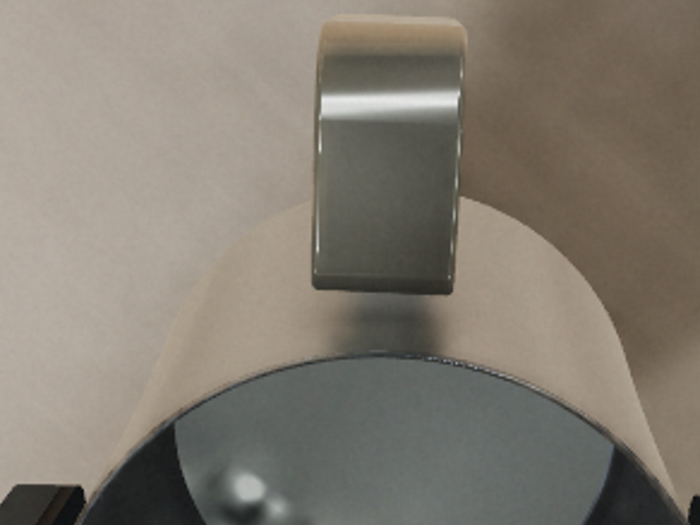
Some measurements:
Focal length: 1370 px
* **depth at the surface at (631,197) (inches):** 10.2
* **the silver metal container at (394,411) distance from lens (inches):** 8.1
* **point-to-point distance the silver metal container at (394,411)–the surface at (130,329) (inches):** 3.2
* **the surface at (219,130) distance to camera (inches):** 10.2
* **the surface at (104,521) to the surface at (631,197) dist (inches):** 5.5
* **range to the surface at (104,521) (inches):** 6.0
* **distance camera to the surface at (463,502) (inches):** 8.1
